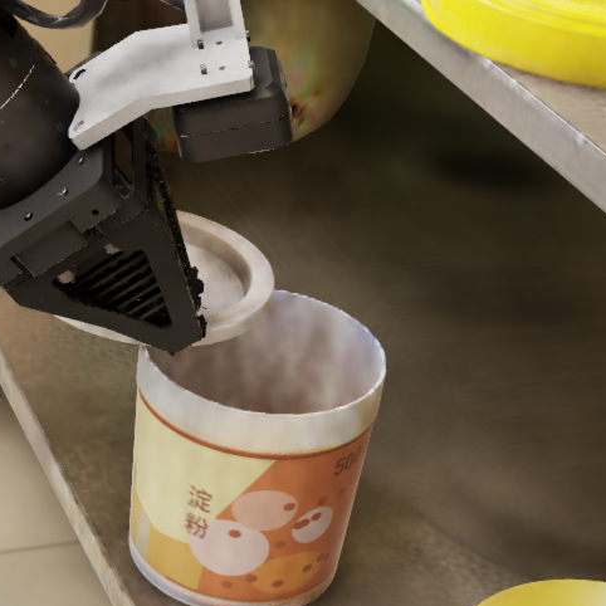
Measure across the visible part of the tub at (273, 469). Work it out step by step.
True size ≈ 10.3 cm
Edge pixels: (134, 428), (360, 473)
Size in pixels = √((360 − 134)² + (473 − 428)²) = 230 px
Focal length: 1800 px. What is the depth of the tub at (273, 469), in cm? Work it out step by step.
Distance = focal length × true size / size in pixels = 1800 × 10.3 / 230 = 80.6 cm
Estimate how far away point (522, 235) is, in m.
1.187
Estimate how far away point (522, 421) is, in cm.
99.3
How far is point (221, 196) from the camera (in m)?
1.193
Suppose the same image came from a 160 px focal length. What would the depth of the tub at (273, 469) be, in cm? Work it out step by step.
Distance = focal length × true size / size in pixels = 160 × 10.3 / 230 = 7.2 cm
